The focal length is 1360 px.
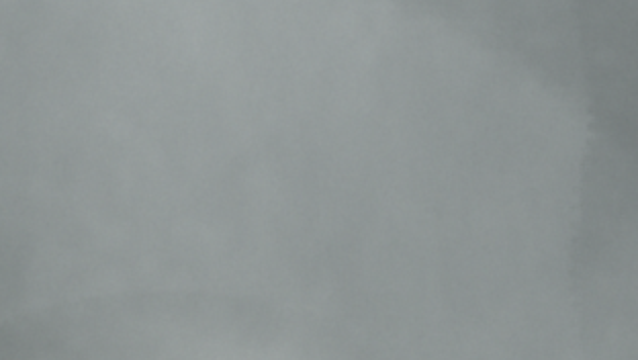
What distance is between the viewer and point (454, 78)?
8.6 cm

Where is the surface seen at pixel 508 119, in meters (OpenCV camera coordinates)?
(0.012, -0.004, 0.084)

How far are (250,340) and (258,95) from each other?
0.04 meters

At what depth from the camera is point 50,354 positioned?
131 millimetres

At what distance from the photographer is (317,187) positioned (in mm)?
104

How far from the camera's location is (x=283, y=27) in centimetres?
9.1

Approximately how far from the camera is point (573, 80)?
7.7cm

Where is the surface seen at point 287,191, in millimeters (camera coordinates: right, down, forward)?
(-2, 1, 106)

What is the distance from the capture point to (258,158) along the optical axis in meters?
0.10

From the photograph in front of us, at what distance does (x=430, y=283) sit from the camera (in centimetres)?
10.4

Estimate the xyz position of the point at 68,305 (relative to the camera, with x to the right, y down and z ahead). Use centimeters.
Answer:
(-2.3, 1.2, 12.5)

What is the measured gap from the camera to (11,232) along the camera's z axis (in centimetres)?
11.4

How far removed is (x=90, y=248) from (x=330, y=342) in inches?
0.89

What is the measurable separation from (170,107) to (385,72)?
0.02 m

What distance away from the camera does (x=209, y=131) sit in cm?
10.3

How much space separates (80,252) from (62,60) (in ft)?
0.08
